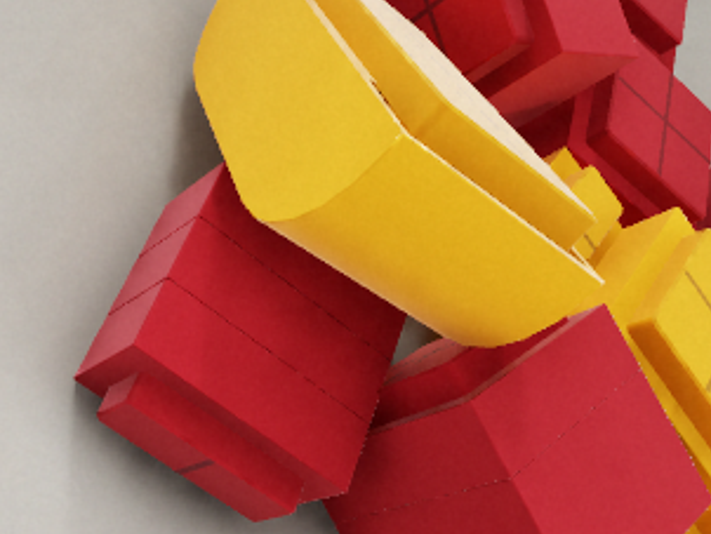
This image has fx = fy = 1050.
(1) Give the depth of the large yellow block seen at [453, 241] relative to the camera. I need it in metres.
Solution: 0.109 m
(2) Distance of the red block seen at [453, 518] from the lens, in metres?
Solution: 0.125 m
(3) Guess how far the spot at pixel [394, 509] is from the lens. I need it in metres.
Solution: 0.131 m
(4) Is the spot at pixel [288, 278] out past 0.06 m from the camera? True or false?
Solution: True
